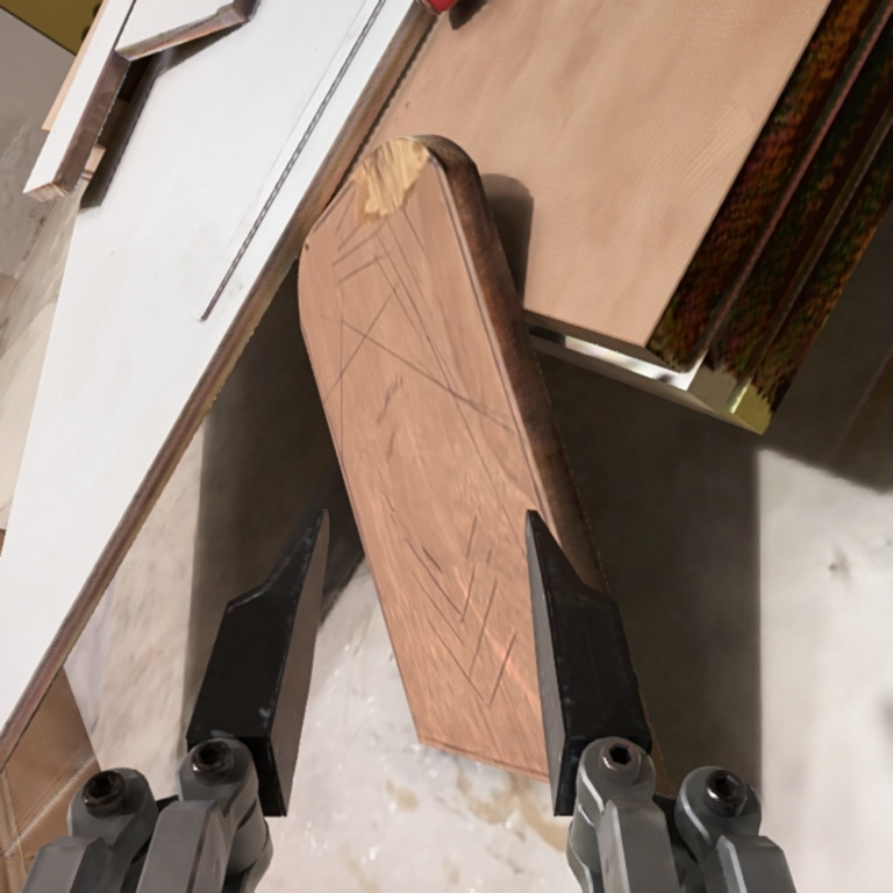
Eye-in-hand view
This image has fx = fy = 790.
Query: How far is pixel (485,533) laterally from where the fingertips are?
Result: 0.019 m to the right.
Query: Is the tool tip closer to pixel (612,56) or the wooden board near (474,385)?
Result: The wooden board near (474,385).
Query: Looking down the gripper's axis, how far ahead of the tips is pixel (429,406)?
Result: 0.138 m.
